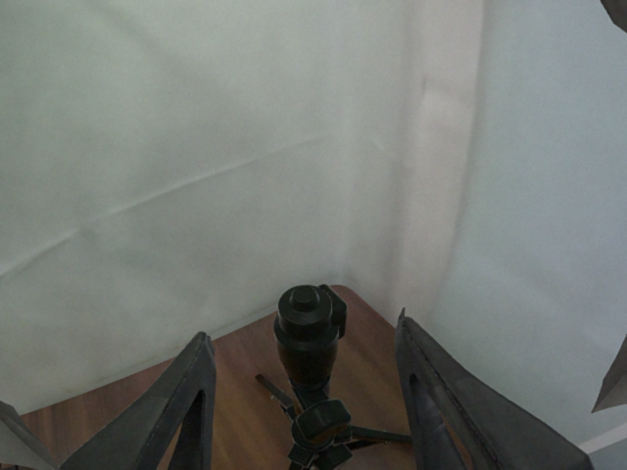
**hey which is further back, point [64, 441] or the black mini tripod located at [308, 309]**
Point [64, 441]

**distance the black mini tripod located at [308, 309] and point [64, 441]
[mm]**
316 millimeters

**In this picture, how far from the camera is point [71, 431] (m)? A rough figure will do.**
0.19 meters

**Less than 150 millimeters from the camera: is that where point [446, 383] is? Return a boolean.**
True

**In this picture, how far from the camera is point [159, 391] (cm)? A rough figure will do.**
6 centimeters

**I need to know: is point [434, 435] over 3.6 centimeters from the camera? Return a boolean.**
True

